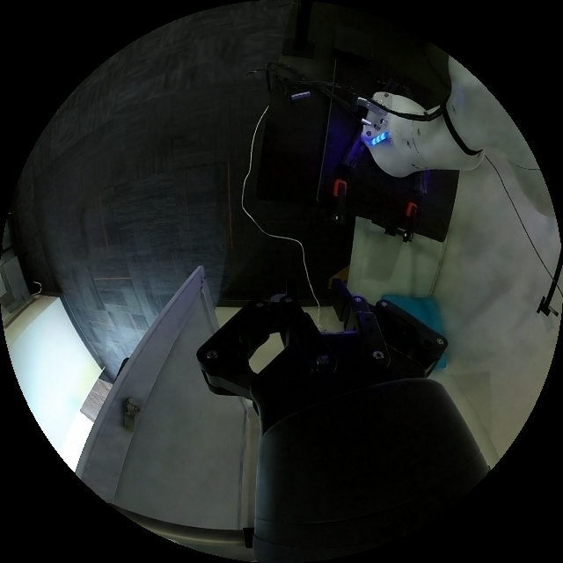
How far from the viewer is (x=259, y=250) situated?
1.33 meters

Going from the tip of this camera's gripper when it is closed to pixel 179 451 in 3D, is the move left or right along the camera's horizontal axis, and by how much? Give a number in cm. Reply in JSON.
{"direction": "left", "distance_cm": 19.4}

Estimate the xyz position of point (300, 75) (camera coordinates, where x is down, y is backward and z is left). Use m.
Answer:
(-0.475, -0.264, -0.044)

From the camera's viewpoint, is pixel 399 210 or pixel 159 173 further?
pixel 159 173

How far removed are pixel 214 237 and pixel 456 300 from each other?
161.5cm

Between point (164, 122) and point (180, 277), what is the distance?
1204 mm

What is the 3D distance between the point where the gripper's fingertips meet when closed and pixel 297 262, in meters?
1.22

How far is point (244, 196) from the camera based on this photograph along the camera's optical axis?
3.792ft

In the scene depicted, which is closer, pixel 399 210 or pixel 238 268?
pixel 399 210

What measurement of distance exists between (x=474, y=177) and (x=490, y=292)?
0.61 meters

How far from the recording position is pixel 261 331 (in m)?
0.12

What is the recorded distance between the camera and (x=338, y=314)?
0.481 feet

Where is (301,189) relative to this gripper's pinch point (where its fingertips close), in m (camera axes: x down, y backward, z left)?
(-0.216, -0.239, -0.018)

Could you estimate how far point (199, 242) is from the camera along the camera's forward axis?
128.1 cm

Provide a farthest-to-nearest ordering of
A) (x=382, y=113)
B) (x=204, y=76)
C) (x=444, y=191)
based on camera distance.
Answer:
1. (x=204, y=76)
2. (x=444, y=191)
3. (x=382, y=113)

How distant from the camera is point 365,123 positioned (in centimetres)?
29.4

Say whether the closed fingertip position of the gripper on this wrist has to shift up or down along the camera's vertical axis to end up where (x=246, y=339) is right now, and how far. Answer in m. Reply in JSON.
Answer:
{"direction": "down", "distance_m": 0.027}

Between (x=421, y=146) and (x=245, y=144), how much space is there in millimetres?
1119

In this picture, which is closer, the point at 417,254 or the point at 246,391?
the point at 246,391

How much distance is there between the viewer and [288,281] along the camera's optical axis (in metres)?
0.16

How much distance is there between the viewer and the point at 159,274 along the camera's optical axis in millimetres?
1378

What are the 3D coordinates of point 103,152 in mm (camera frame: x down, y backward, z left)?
(-1059, -850, 1464)

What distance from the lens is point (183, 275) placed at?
139.4cm

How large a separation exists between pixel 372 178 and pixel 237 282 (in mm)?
1217

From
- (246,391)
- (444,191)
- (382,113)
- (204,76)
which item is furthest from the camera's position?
(204,76)

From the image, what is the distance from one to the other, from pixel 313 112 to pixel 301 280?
46.70 inches

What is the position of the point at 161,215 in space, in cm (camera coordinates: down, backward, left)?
(-47.6, -117.0, 87.1)
